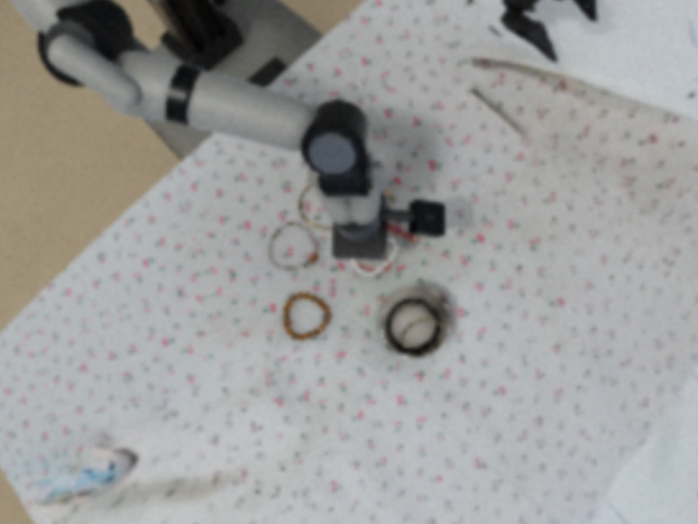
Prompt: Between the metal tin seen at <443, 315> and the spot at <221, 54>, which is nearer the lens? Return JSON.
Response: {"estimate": "metal tin seen at <443, 315>"}

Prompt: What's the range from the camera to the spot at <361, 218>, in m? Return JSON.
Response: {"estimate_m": 0.615}

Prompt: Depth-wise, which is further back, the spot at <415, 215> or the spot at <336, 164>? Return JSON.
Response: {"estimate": "spot at <415, 215>"}

